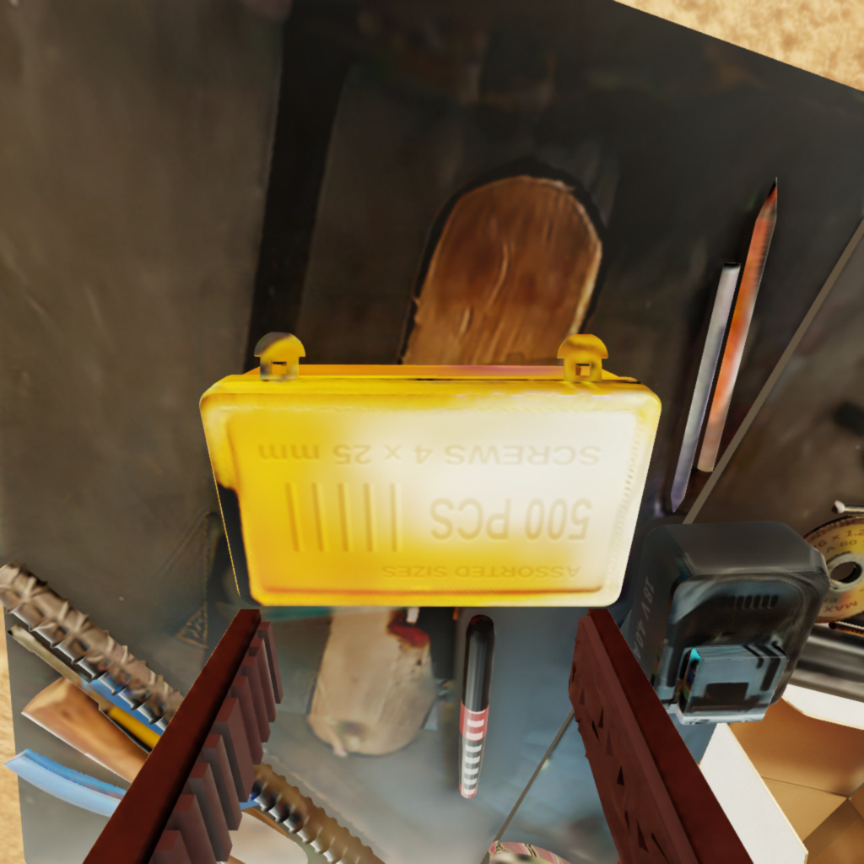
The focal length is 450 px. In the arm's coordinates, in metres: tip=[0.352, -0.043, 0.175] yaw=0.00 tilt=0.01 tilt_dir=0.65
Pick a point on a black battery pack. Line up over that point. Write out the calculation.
Black battery pack: at (761, 582)
Spot straight below the gripper: (426, 462)
Offset right in the image ≈ 0.162 m
Offset up in the image ≈ -0.072 m
Image right, in the arm's axes = (cos(yaw), sin(yaw)) = (cos(0.00), sin(0.00)) = (1.000, 0.000)
Image up, in the arm's axes = (-sin(yaw), cos(yaw)) = (0.000, 1.000)
Move = offset right × image right + offset up × image up = 0.162 × (1.000, 0.000) + (-0.072) × (0.000, 1.000) = (0.162, -0.072) m
Target = tip + move = (0.352, -0.043) + (0.162, -0.072) = (0.514, -0.115) m
Distance to move = √(0.162² + (-0.072)²) = 0.177 m
Lined up before the move (within 0.02 m)? 0.177 ≥ 0.02, so no
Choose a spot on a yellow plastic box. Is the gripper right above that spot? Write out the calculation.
Yellow plastic box: at (328, 483)
Spot straight below the gripper: (426, 462)
Offset right in the image ≈ -0.040 m
Offset up in the image ≈ -0.010 m
Image right, in the arm's axes = (cos(yaw), sin(yaw)) = (cos(0.00), sin(0.00)) = (1.000, 0.000)
Image up, in the arm's axes = (-sin(yaw), cos(yaw)) = (0.000, 1.000)
Move = offset right × image right + offset up × image up = -0.040 × (1.000, 0.000) + (-0.010) × (0.000, 1.000) = (-0.040, -0.010) m
Target = tip + move = (0.352, -0.043) + (-0.040, -0.010) = (0.312, -0.053) m
Distance to move = √((-0.040)² + (-0.010)²) = 0.041 m
Lined up (within 0.02 m)? 0.041 ≥ 0.02, so no
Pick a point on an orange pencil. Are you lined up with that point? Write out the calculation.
Orange pencil: at (753, 266)
Spot straight below the gripper: (426, 462)
Offset right in the image ≈ 0.142 m
Offset up in the image ≈ 0.071 m
Image right, in the arm's axes = (cos(yaw), sin(yaw)) = (cos(0.00), sin(0.00)) = (1.000, 0.000)
Image up, in the arm's axes = (-sin(yaw), cos(yaw)) = (0.000, 1.000)
Move = offset right × image right + offset up × image up = 0.142 × (1.000, 0.000) + 0.071 × (0.000, 1.000) = (0.142, 0.071) m
Target = tip + move = (0.352, -0.043) + (0.142, 0.071) = (0.494, 0.028) m
Distance to move = √(0.142² + 0.071²) = 0.159 m
Lined up (within 0.02 m)? 0.159 ≥ 0.02, so no
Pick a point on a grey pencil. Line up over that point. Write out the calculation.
Grey pencil: at (710, 361)
Spot straight below the gripper: (426, 462)
Offset right in the image ≈ 0.133 m
Offset up in the image ≈ 0.029 m
Image right, in the arm's axes = (cos(yaw), sin(yaw)) = (cos(0.00), sin(0.00)) = (1.000, 0.000)
Image up, in the arm's axes = (-sin(yaw), cos(yaw)) = (0.000, 1.000)
Move = offset right × image right + offset up × image up = 0.133 × (1.000, 0.000) + 0.029 × (0.000, 1.000) = (0.133, 0.029) m
Target = tip + move = (0.352, -0.043) + (0.133, 0.029) = (0.485, -0.014) m
Distance to move = √(0.133² + 0.029²) = 0.136 m
Lined up before the move (within 0.02 m)? 0.136 ≥ 0.02, so no
